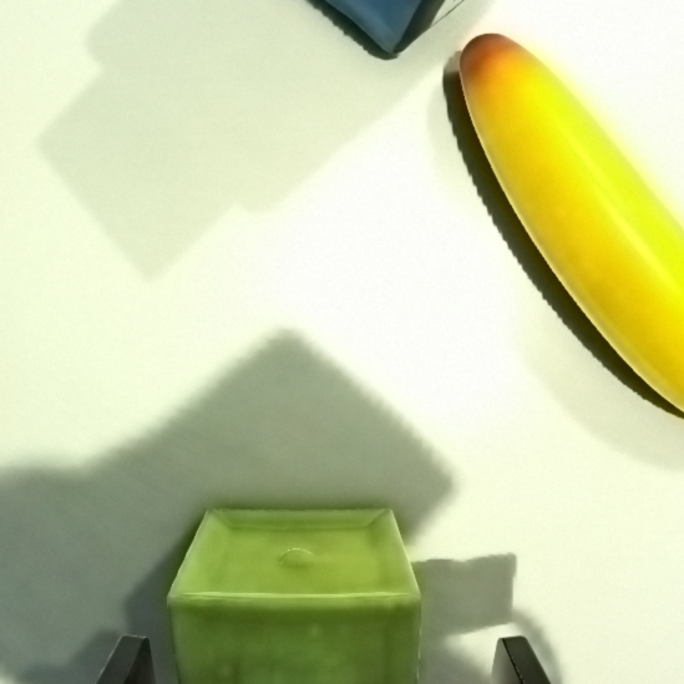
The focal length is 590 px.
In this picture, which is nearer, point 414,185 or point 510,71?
point 510,71

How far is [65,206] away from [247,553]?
0.362 ft

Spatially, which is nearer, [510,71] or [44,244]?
[510,71]

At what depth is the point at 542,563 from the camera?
0.583 feet

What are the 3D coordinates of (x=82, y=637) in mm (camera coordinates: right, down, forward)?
(-86, 106, 175)

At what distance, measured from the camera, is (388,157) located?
0.160 m

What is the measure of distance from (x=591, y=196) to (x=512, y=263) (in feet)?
0.124

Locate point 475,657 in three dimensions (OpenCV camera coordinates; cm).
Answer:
(4.5, 10.9, 18.1)

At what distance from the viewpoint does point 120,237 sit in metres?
0.159

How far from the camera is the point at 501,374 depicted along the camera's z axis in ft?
0.554

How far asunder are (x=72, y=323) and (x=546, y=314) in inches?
5.47

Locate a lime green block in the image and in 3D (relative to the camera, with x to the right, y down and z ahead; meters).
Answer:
(259,628), at (-0.017, 0.064, 0.121)

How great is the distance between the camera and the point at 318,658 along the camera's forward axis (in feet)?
0.401

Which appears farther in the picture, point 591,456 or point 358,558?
point 591,456

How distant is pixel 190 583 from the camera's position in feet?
0.410

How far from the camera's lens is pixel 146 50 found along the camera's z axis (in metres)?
0.153

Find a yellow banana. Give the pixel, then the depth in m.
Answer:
(654, 258), 0.130 m

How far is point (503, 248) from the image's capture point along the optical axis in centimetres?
16.4

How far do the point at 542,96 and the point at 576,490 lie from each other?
0.119 metres
